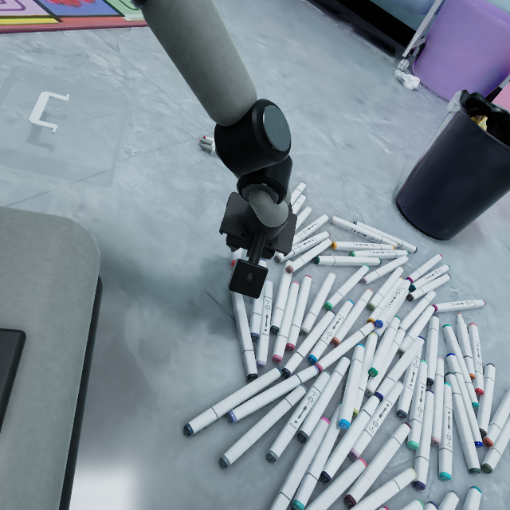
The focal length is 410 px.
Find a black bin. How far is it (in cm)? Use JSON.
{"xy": [477, 160], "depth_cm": 80.6}
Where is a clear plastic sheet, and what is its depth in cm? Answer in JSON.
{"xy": [58, 123], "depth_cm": 67.9}
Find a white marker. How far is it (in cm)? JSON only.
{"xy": [403, 476], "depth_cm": 52.0}
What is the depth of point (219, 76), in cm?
36.8
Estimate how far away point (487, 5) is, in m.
1.753
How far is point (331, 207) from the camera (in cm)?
88.1
